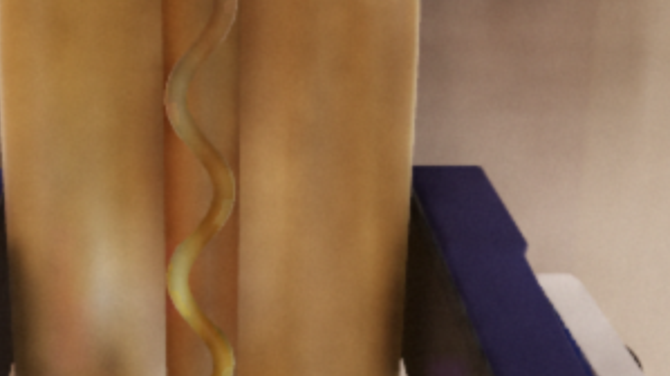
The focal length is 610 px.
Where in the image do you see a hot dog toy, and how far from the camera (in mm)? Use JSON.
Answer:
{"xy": [187, 175], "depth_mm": 63}

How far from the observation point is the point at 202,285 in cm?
6.6

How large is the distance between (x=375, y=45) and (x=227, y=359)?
0.038 m

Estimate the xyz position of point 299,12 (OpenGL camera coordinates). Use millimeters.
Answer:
(-4, 18, -63)

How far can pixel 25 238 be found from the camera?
0.212 feet

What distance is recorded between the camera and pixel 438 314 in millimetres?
72

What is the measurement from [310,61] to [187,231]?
2.2 centimetres

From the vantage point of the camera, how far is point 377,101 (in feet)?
0.222

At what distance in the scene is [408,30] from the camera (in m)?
0.069

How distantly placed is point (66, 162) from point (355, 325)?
0.123 feet

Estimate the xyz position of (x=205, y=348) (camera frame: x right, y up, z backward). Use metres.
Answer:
(-0.014, -0.018, -0.068)

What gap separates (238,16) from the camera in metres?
0.062

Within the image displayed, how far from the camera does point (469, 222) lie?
0.254 ft

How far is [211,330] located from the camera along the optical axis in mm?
67

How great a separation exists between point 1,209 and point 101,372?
0.076ft
